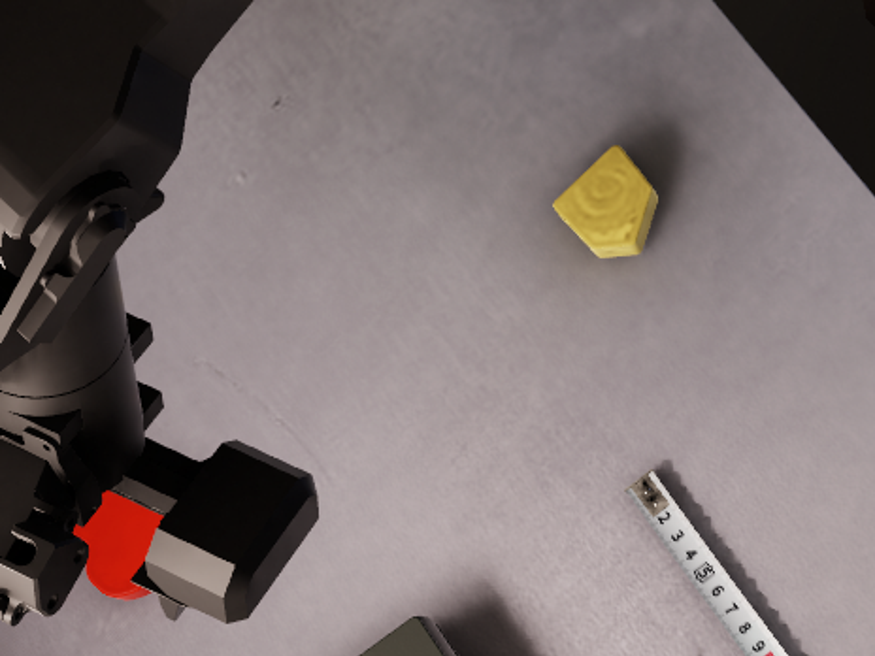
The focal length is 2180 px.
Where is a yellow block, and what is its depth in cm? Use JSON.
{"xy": [613, 208], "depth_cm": 98.0}
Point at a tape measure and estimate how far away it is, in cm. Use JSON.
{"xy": [643, 492], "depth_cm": 96.0}
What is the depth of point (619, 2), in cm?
102.1
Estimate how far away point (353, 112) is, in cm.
103.6
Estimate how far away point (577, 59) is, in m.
1.019
